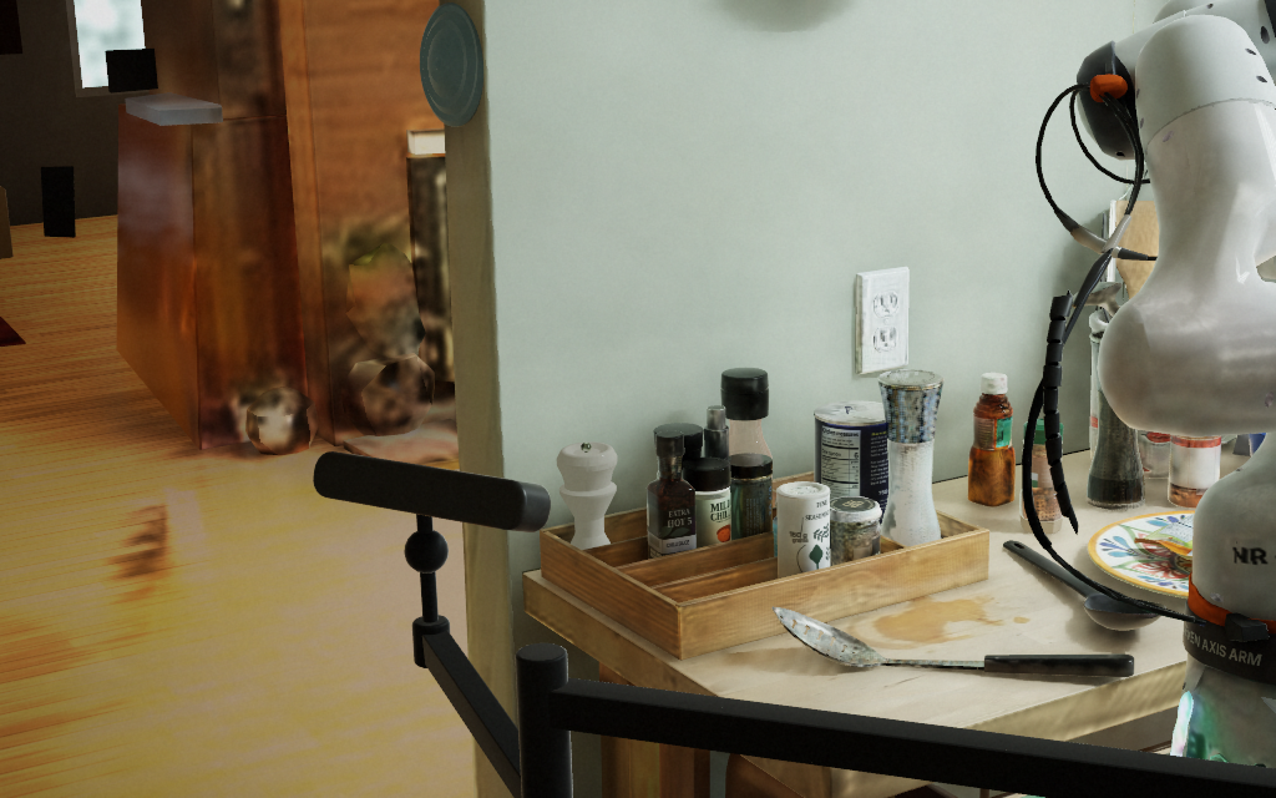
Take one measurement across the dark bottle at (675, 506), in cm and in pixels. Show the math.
Actual size ≈ 4.8 cm
Edges: (646, 508), (695, 506)
Apparent size = √((695 - 646)² + (508 - 506)²) = 49 px
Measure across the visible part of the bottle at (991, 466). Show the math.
Actual size ≈ 12.6 cm
Edges: (990, 507), (994, 394)
Apparent size = √((994 - 990)² + (507 - 394)²) = 113 px
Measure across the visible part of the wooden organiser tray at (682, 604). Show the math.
Actual size ≈ 40.1 cm
Edges: (550, 582), (960, 586)
Apparent size = √((960 - 550)² + (586 - 582)²) = 410 px
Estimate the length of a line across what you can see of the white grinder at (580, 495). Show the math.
Actual size ≈ 5.3 cm
Edges: (560, 495), (614, 495)
Apparent size = 614 - 560 = 54 px
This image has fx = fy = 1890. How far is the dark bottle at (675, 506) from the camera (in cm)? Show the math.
Distance from the camera = focal length · actual size / apparent size = 1890 · 4.8 / 49 = 185.1 cm
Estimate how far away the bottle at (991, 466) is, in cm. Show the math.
Distance from the camera = focal length · actual size / apparent size = 1890 · 12.6 / 113 = 210.7 cm
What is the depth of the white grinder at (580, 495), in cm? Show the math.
Distance from the camera = focal length · actual size / apparent size = 1890 · 5.3 / 54 = 185.5 cm
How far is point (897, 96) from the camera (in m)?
2.047
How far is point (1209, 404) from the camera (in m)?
1.343
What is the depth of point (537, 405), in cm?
190.3
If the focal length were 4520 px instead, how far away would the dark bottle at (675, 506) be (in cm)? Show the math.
Distance from the camera = focal length · actual size / apparent size = 4520 · 4.8 / 49 = 442.8 cm
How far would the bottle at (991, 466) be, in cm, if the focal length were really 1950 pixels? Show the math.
Distance from the camera = focal length · actual size / apparent size = 1950 · 12.6 / 113 = 217.4 cm
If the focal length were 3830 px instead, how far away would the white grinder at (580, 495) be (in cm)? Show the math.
Distance from the camera = focal length · actual size / apparent size = 3830 · 5.3 / 54 = 375.9 cm
